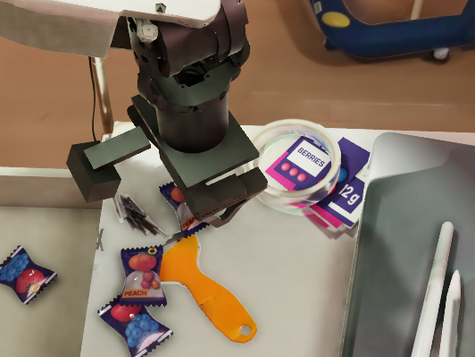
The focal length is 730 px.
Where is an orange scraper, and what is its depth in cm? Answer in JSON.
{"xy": [185, 259], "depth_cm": 65.1}
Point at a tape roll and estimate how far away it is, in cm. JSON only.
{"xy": [312, 132], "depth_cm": 71.8}
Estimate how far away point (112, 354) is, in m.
0.604
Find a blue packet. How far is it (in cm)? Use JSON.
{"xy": [19, 279], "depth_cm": 72.4}
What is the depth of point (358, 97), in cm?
171.6
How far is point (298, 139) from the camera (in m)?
0.730
